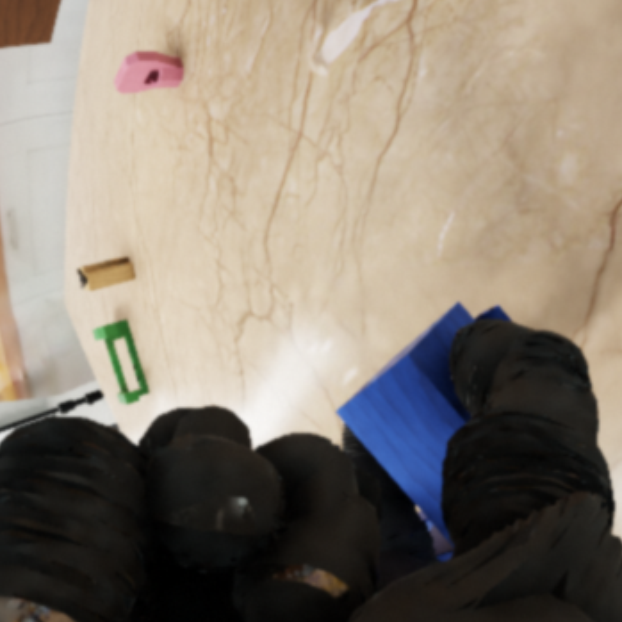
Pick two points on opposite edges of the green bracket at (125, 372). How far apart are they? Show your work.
True span: about 8.9 cm
Edge pixels: (109, 324), (135, 402)
Apparent span = sqrt((135 - 109)^2 + (402 - 324)^2) = 82 px
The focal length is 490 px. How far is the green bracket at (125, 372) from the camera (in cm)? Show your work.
Depth = focal length * true span / apparent span = 490 * 8.9 / 82 = 53.2 cm
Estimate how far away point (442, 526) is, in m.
0.115
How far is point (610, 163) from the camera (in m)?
0.131
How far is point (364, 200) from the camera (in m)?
0.224
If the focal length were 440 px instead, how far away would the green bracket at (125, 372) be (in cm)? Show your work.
Depth = focal length * true span / apparent span = 440 * 8.9 / 82 = 47.8 cm
